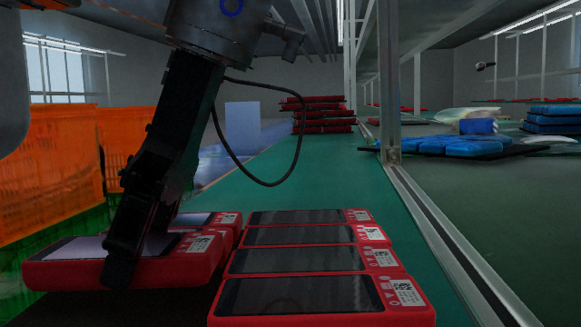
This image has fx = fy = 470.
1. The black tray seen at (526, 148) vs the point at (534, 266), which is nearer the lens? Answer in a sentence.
Of the black tray seen at (526, 148) and the point at (534, 266), the shallower in depth is the point at (534, 266).
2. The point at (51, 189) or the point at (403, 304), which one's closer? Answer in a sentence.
Looking at the point at (403, 304) and the point at (51, 189), the camera sits closer to the point at (403, 304).
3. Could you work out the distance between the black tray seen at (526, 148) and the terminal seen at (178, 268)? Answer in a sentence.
Taking depth into account, the black tray seen at (526, 148) and the terminal seen at (178, 268) are 95.7 centimeters apart.
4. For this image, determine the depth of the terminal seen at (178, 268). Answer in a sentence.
The terminal seen at (178, 268) has a depth from the camera of 29.3 centimeters.
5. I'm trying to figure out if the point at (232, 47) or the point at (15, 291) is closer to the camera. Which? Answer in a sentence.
In the depth comparison of the point at (232, 47) and the point at (15, 291), the closer one is the point at (232, 47).
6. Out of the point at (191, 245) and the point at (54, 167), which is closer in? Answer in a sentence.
Of the point at (191, 245) and the point at (54, 167), the lower depth value goes to the point at (191, 245).
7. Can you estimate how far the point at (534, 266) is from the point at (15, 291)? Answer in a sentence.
Between the point at (15, 291) and the point at (534, 266), the distance is 151.8 centimeters.
